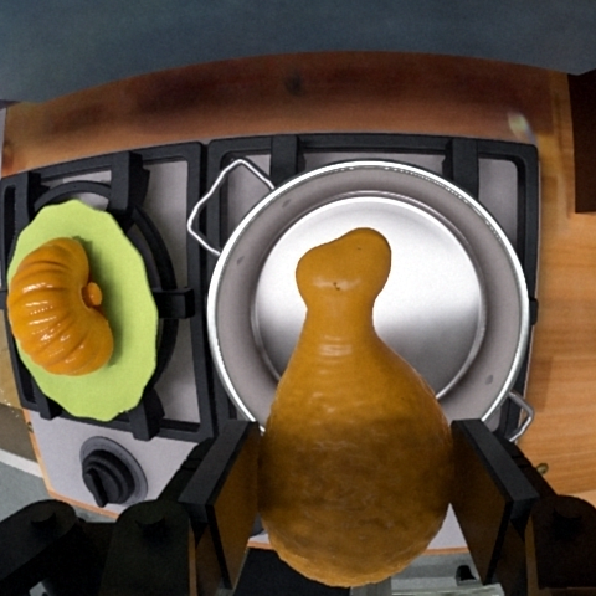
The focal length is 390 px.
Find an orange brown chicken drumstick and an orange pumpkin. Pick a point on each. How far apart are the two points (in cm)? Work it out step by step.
Orange brown chicken drumstick: at (355, 501), depth ≈ 6.6 cm
Orange pumpkin: at (63, 344), depth ≈ 12.9 cm
Difference in the image plane ≈ 11.7 cm
Depth difference = 12.9 − 6.6 = 6.3 cm
Total distance = √(difference in the image plane² + depth difference²) = √(11.7² + 6.3²) = 13.3 cm
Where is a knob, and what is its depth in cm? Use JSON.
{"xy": [112, 460], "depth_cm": 19.0}
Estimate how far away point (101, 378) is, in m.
0.161
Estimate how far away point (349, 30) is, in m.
0.103
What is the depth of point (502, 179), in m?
0.164
